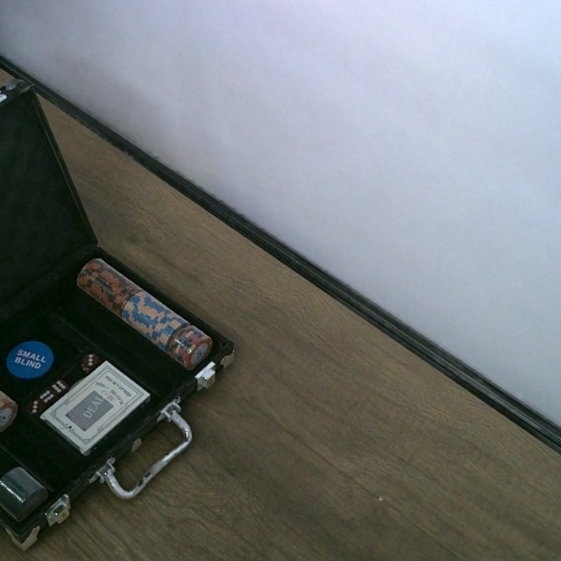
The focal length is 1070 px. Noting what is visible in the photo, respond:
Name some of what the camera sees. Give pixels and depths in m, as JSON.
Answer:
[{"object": "blue small blind button", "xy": [23, 361], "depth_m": 1.132}, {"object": "white card pack", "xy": [79, 441], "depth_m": 1.052}]

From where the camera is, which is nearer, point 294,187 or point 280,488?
point 280,488

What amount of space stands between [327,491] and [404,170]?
32.9 cm

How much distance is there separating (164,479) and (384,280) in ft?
1.11

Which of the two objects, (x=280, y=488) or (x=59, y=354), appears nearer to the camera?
(x=280, y=488)

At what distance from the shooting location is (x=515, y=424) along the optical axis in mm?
1120

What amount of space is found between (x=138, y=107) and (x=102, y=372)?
0.39 m

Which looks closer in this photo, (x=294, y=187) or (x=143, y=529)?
(x=143, y=529)

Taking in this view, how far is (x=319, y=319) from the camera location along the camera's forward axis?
3.930ft

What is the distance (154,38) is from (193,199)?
0.676 ft

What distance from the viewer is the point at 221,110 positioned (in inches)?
48.24

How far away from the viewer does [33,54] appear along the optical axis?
4.732 ft

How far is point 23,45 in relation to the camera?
4.745 feet

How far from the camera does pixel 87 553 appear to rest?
1007 mm

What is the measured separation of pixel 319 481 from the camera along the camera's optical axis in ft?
3.50

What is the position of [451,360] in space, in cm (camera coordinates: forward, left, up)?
(118.7, -19.0, -8.9)

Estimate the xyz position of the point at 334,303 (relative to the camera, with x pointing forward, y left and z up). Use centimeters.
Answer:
(121.3, -6.1, -2.6)

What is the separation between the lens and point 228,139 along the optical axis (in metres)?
1.25
